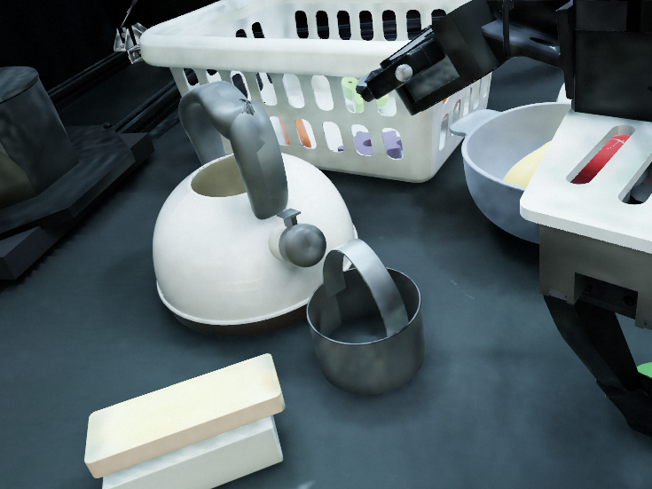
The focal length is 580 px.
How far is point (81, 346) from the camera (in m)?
0.33
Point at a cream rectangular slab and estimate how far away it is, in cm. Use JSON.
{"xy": [205, 396], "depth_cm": 24.0}
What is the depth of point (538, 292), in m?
0.32
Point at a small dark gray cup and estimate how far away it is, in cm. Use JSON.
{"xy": [333, 359], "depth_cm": 26.6}
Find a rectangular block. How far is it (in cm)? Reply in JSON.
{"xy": [153, 482], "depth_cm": 22.8}
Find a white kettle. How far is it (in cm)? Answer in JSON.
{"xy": [239, 274], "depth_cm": 29.9}
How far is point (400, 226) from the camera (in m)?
0.39
